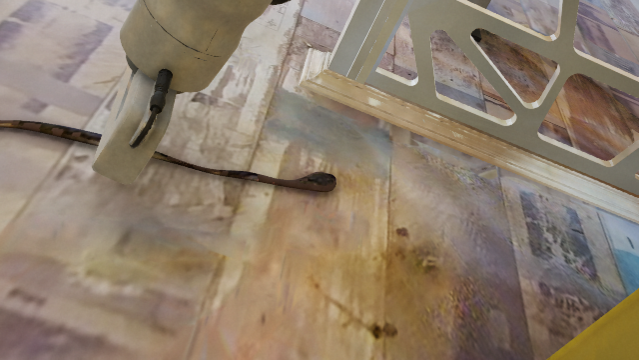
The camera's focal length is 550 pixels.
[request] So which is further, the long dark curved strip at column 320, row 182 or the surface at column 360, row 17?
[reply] The surface at column 360, row 17.
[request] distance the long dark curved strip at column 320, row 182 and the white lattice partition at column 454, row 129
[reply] 27.6 centimetres.
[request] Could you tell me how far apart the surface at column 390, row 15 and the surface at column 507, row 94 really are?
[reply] 20.9 centimetres.
